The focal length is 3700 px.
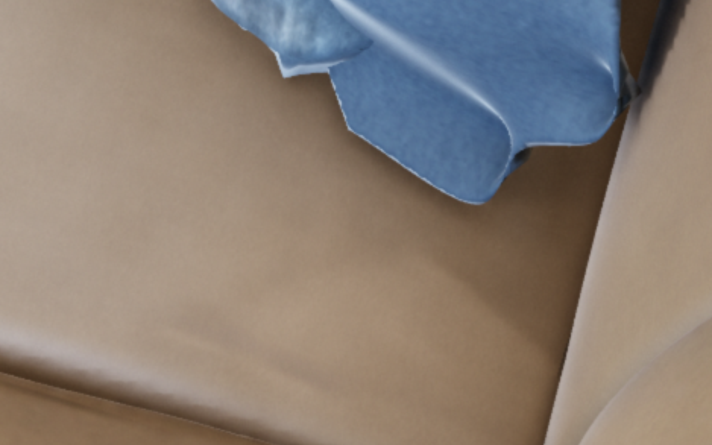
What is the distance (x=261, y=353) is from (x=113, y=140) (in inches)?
5.20

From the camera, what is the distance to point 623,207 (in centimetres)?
173.6

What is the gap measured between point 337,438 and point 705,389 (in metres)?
0.356

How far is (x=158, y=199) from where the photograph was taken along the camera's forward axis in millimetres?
1859

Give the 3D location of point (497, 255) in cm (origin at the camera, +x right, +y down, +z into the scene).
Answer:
(7.2, 1.7, 189.7)

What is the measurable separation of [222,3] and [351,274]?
15.1cm

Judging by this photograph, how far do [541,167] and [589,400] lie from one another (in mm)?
237

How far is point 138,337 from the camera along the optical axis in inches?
72.51

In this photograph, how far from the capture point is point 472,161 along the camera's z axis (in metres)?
1.866

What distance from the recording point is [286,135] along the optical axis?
1880 mm

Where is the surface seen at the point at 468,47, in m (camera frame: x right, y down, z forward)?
(0.054, -0.083, 1.765)

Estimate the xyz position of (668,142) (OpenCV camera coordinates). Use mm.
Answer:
(143, -37, 1696)

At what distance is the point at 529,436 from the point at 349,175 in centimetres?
16.1

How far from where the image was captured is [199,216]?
1.859 metres

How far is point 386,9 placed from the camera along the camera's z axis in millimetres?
1757

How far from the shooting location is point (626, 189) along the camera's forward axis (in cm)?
174.2

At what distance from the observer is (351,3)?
5.811 feet

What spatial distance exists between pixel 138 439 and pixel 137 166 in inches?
5.67
